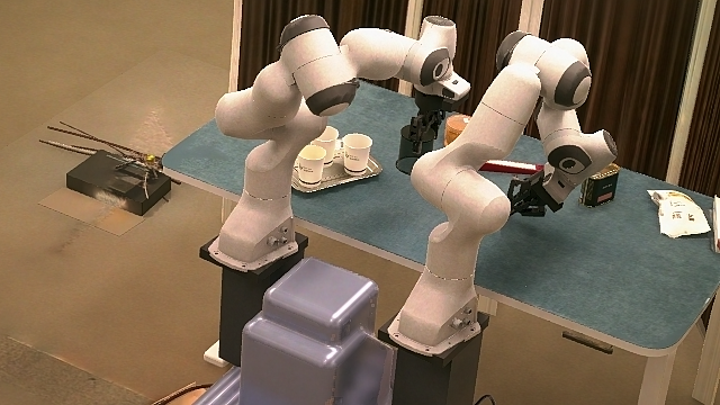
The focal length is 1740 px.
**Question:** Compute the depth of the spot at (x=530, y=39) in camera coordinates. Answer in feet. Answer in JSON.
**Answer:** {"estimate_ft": 12.4}

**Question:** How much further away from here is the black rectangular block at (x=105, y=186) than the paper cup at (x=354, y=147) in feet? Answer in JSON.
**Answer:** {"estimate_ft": 3.6}

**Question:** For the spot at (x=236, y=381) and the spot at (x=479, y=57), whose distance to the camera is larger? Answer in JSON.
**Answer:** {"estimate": "spot at (x=479, y=57)"}

